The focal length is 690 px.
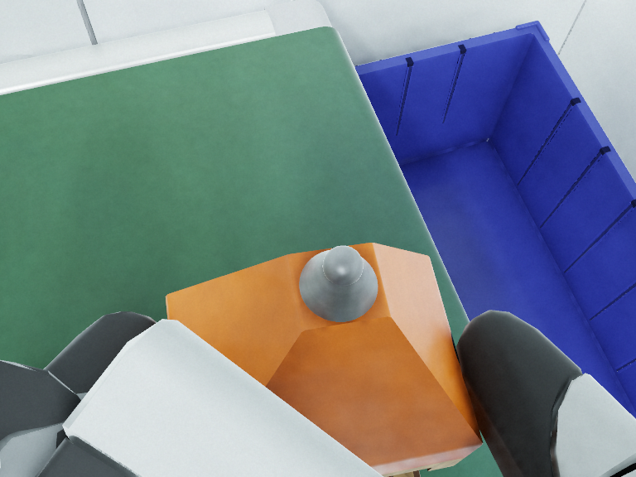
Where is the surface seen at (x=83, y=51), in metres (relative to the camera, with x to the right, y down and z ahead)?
(-0.131, -0.104, 0.393)

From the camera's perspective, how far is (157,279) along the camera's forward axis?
0.339m

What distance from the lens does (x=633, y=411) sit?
50.8cm

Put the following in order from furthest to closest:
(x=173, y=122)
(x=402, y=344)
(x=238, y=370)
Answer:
1. (x=173, y=122)
2. (x=402, y=344)
3. (x=238, y=370)

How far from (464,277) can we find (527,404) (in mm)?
462

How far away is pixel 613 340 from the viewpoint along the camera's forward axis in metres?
0.510

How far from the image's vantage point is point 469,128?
0.584 metres

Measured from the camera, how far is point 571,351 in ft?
1.729

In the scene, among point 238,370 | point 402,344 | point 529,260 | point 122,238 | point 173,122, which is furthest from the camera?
point 529,260

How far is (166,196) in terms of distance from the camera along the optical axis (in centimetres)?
35.9

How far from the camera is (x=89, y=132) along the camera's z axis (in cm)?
37.3

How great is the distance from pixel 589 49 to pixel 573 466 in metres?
0.547

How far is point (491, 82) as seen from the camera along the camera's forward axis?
1.764ft

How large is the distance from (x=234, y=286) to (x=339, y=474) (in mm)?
63

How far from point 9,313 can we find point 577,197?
38.4 centimetres

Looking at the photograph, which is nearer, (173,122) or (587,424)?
(587,424)

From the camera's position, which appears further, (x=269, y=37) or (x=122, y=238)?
(x=269, y=37)

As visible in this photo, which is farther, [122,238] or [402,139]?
[402,139]

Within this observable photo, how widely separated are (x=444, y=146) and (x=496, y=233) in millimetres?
89

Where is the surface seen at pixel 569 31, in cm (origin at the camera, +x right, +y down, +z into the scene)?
(21.7, -17.8, 58.8)

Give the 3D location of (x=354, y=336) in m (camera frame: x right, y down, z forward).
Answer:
(0.004, 0.011, 0.079)

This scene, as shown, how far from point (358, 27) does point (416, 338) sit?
1.420 ft

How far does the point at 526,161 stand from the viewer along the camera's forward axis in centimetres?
55.9
